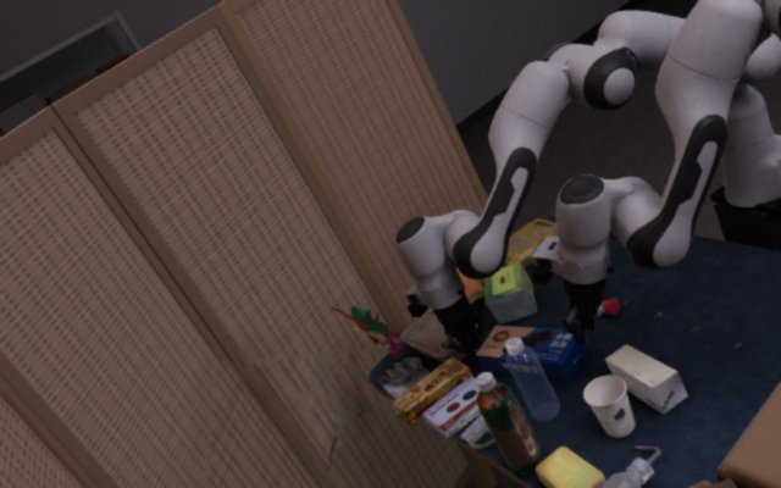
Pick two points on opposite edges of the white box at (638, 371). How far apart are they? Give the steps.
Actual span ~ 14.3 cm
Opposite edges: (611, 353), (682, 400)
Span in the image = sqrt((682 - 611)**2 + (400 - 353)**2) = 85 px
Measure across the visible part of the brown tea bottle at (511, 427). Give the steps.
Actual span ~ 6.6 cm
Opposite edges: (493, 437), (528, 420)
Span in the image = sqrt((528 - 493)**2 + (437 - 420)**2) = 39 px
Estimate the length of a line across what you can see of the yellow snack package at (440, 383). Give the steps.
Actual span ~ 17.7 cm
Opposite edges: (399, 417), (464, 365)
Span in the image = sqrt((464 - 399)**2 + (417 - 365)**2) = 83 px
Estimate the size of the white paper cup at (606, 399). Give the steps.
Actual span ~ 10.2 cm
Opposite edges: (601, 377), (615, 436)
Span in the image = sqrt((615 - 601)**2 + (436 - 377)**2) = 61 px
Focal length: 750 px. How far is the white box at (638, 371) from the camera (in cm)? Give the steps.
Depth = focal length * actual span / span in the image = 750 * 14.3 / 85 = 126.2 cm
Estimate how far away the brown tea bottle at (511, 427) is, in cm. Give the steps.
Depth = focal length * actual span / span in the image = 750 * 6.6 / 39 = 126.9 cm
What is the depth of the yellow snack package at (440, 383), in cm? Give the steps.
Depth = focal length * actual span / span in the image = 750 * 17.7 / 83 = 159.9 cm
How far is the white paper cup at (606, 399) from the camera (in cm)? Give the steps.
Depth = focal length * actual span / span in the image = 750 * 10.2 / 61 = 125.4 cm
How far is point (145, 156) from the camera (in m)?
1.592
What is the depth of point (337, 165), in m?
1.980
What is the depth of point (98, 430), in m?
1.309
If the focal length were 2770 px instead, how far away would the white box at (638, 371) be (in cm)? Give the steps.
Depth = focal length * actual span / span in the image = 2770 * 14.3 / 85 = 466.0 cm
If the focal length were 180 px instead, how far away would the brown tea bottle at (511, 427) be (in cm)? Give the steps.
Depth = focal length * actual span / span in the image = 180 * 6.6 / 39 = 30.5 cm
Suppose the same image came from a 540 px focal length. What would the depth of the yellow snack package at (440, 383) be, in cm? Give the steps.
Depth = focal length * actual span / span in the image = 540 * 17.7 / 83 = 115.2 cm
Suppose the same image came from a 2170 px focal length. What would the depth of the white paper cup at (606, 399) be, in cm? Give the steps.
Depth = focal length * actual span / span in the image = 2170 * 10.2 / 61 = 362.9 cm
